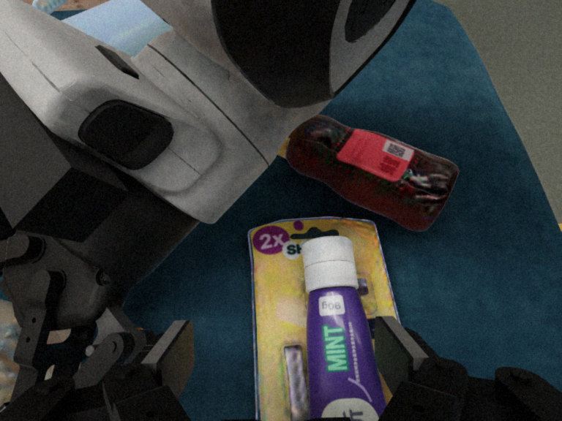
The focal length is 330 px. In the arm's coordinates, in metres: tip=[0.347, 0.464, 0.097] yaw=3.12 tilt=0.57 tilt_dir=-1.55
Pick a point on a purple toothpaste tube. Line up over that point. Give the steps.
Purple toothpaste tube: at (331, 294)
Spot straight below the gripper: (287, 352)
Offset right in the image: about 0.026 m
Offset up in the image: about 0.027 m
Image right, in the arm's axes = (cos(yaw), sin(yaw)) = (cos(3.12), sin(3.12)) = (-1.000, 0.022)
Image up, in the arm's axes = (-sin(yaw), cos(yaw)) = (-0.022, -1.000)
Move = offset right * image right + offset up * image up = 0.026 * (-1.000, 0.022) + 0.027 * (-0.022, -1.000) = (-0.027, -0.026) m
Target = tip + move = (0.347, 0.464) + (-0.027, -0.026) = (0.320, 0.438) m
Length of the move = sqrt((-0.027)^2 + (-0.026)^2) = 0.037 m
Lined up before moving (within 0.02 m)? 0.037 >= 0.02, so no
